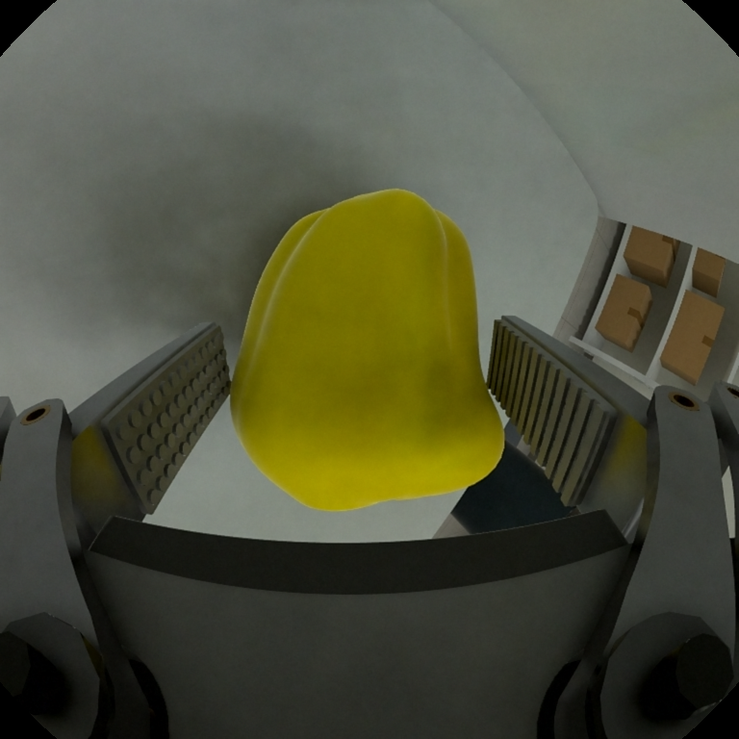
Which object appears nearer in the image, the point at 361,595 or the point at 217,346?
the point at 361,595

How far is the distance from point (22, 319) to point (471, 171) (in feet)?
0.70

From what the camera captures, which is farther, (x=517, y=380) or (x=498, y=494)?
(x=498, y=494)

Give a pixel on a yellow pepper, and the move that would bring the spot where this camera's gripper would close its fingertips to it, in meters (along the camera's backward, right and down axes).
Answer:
(394, 318), offset (0.046, 0.008, -0.001)

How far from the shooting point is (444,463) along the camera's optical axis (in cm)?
7.0

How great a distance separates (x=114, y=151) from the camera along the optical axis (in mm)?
72

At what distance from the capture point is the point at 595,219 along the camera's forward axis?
0.22 metres

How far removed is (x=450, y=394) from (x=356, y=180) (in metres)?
0.10

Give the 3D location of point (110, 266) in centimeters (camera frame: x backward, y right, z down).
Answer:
(-9.0, -9.3, -3.7)

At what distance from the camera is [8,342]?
0.244ft

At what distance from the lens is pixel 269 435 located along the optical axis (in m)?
0.07

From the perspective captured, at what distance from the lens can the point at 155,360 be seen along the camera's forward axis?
0.209ft

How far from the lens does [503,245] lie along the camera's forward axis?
180 mm

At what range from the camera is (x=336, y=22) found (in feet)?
0.26

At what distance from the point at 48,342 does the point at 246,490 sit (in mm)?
126

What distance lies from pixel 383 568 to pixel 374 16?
17.6cm

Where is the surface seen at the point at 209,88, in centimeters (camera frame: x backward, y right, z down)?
(-7.7, -5.6, -9.8)

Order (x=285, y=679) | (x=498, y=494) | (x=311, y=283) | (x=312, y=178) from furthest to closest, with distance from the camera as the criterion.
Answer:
1. (x=498, y=494)
2. (x=312, y=178)
3. (x=311, y=283)
4. (x=285, y=679)
